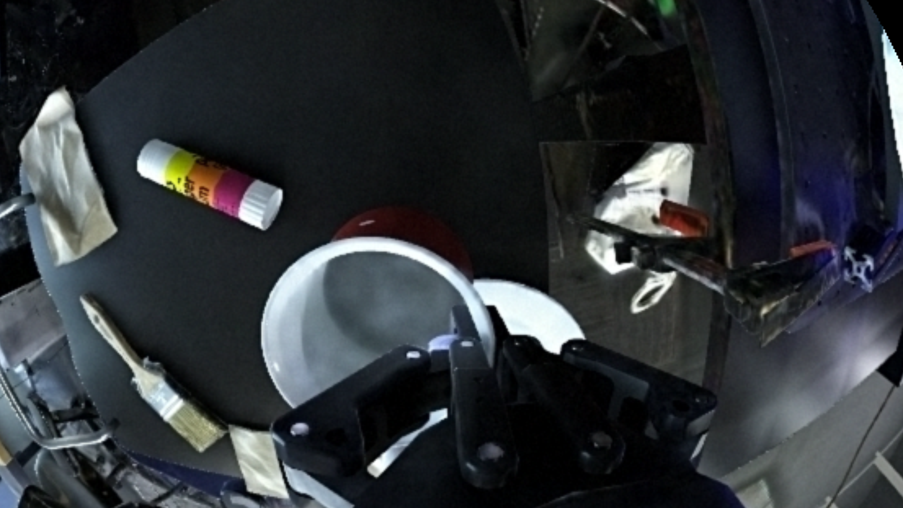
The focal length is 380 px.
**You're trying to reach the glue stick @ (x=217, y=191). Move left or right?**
To reach the glue stick @ (x=217, y=191), the hand has to go left.

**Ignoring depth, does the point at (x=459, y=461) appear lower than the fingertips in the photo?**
Yes.

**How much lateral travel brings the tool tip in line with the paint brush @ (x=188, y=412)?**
Measured sideways from the fingers, the position of the paint brush @ (x=188, y=412) is 9.7 in left.

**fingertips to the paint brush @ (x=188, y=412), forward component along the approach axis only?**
The fingertips would draw even with the paint brush @ (x=188, y=412) after a forward move of 4.2 in.

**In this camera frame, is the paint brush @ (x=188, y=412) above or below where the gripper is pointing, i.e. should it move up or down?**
From the wrist cam's viewpoint, getting the tool on the paint brush @ (x=188, y=412) means going down.

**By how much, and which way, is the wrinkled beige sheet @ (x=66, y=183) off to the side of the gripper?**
Measured left/right from the fingertips, the wrinkled beige sheet @ (x=66, y=183) sits 14.0 in left.

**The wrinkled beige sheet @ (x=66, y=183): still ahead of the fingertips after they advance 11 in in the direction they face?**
no

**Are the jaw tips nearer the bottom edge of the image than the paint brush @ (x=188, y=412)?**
No.

